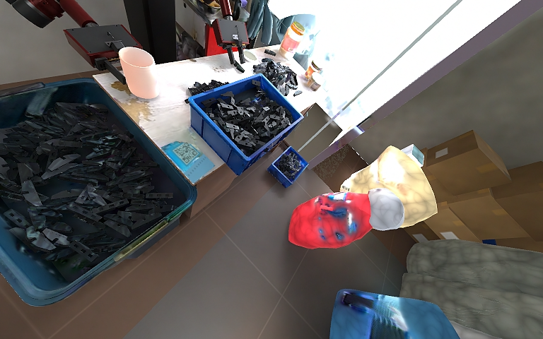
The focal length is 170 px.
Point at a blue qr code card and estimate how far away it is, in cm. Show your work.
Location: (194, 169)
Edge pixels: (173, 142), (204, 174)
Apparent size = sqrt((204 - 173)^2 + (174 - 142)^2) = 45 px
True size: about 14.2 cm
Depth = focal length * true size / apparent size = 170 * 14.2 / 45 = 53.6 cm
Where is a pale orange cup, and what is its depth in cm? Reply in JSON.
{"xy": [138, 82], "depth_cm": 49.8}
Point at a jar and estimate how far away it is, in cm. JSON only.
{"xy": [293, 40], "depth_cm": 97.2}
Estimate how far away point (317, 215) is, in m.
1.12
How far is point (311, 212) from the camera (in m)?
1.19
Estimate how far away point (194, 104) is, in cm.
47.1
